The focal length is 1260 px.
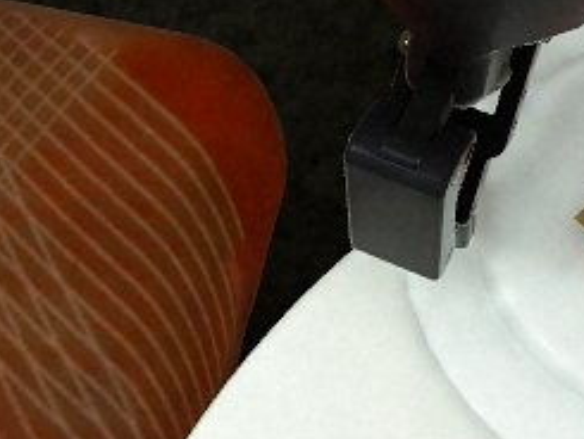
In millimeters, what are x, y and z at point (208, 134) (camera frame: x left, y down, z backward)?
(50, -51, -749)

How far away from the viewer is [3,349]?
712 millimetres

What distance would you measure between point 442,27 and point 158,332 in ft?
1.442

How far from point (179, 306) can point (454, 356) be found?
32.2cm

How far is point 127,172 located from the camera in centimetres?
74.4

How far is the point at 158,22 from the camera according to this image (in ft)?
4.260

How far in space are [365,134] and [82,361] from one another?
42.6 cm

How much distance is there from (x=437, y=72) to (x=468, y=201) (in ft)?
0.168

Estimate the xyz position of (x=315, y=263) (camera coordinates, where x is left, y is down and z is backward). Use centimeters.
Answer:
(-2.2, 4.1, -118.9)

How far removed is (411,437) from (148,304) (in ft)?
1.054

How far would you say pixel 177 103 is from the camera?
2.481ft

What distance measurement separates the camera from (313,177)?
1219 millimetres

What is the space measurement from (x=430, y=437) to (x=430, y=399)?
0.012m

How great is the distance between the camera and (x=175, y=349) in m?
0.714

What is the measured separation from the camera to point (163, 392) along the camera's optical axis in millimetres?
706

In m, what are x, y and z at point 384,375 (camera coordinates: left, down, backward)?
(-0.031, 0.052, -0.424)

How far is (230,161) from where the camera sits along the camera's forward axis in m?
0.751

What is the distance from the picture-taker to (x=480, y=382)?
0.416 m
